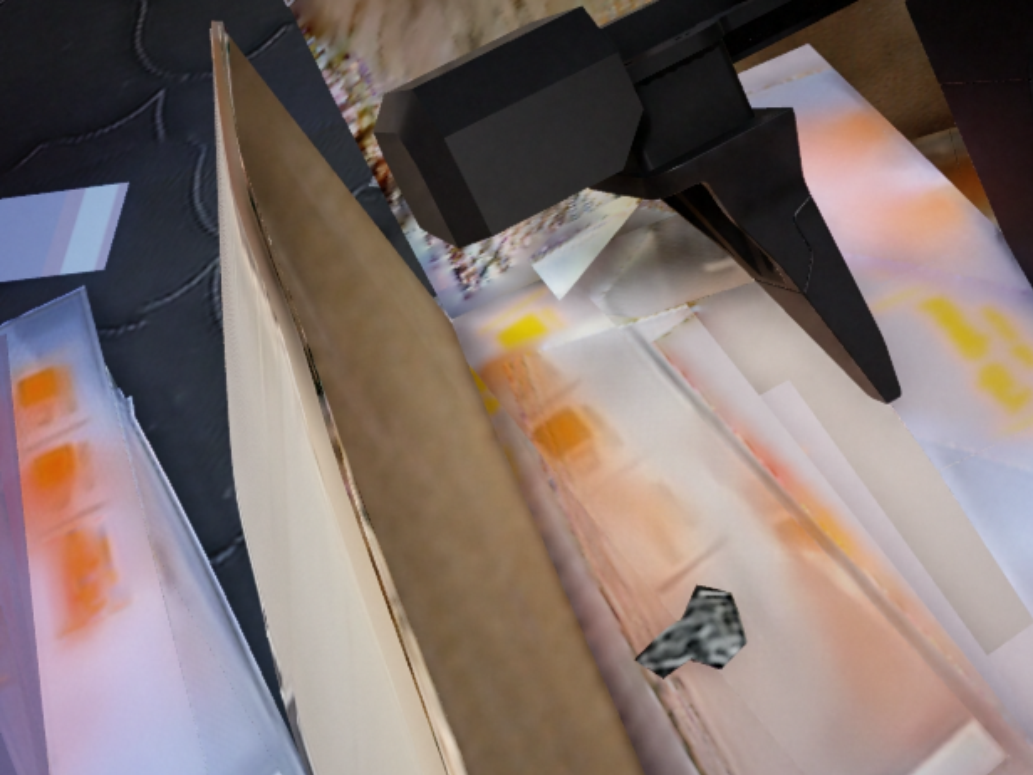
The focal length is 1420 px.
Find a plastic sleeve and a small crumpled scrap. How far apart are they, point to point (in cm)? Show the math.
Plastic sleeve: pixel (54, 361), depth ≈ 52.7 cm
Small crumpled scrap: pixel (715, 646), depth ≈ 39.6 cm
Difference across the image ≈ 25.3 cm
Depth difference = 52.7 - 39.6 = 13.1 cm
Distance = sqrt(difference across the image^2 + depth difference^2) = sqrt(25.3^2 + 13.1^2) = 28.5 cm
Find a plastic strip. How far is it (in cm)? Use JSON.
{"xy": [61, 249], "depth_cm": 56.6}
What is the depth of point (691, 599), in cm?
40.7
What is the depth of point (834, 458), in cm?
43.7
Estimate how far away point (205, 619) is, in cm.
45.5
